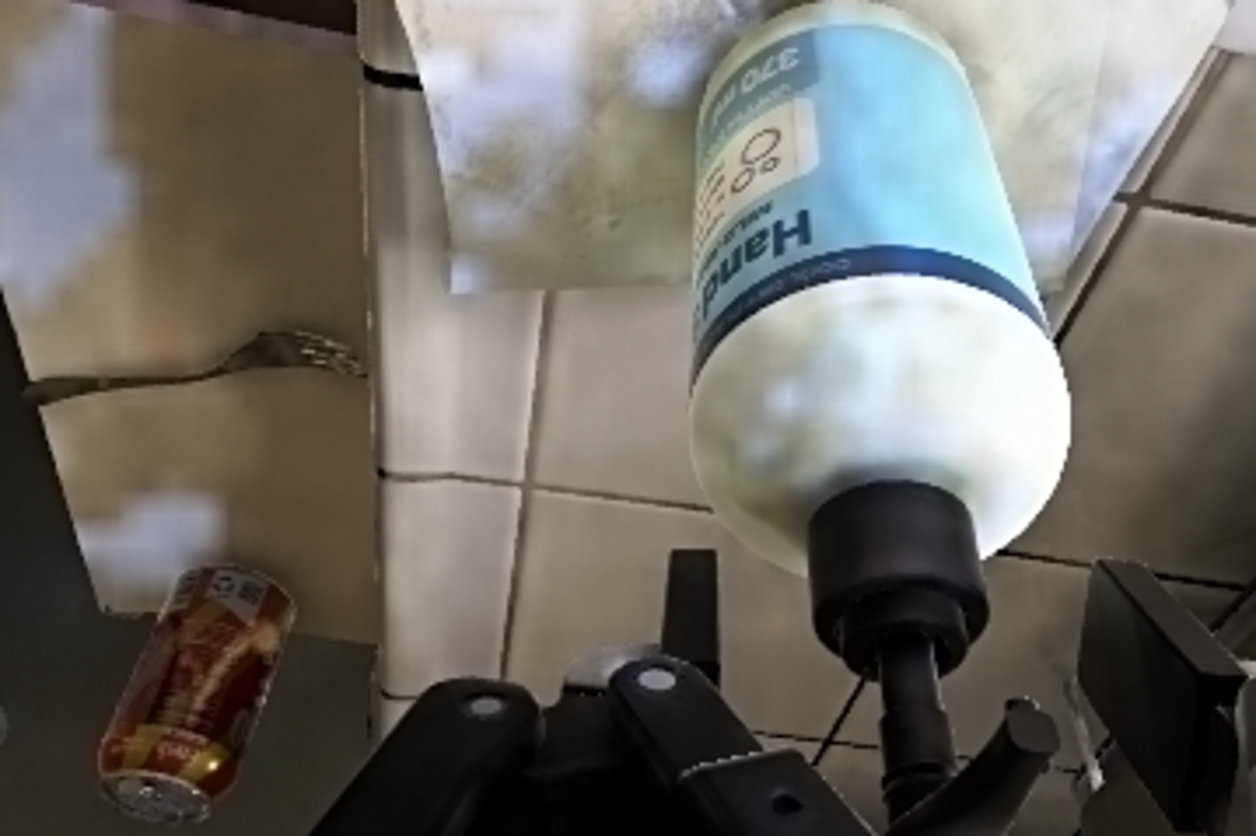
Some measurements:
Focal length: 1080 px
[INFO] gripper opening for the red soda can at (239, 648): 64 mm
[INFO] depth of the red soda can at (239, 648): 555 mm
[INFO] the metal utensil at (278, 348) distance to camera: 472 mm
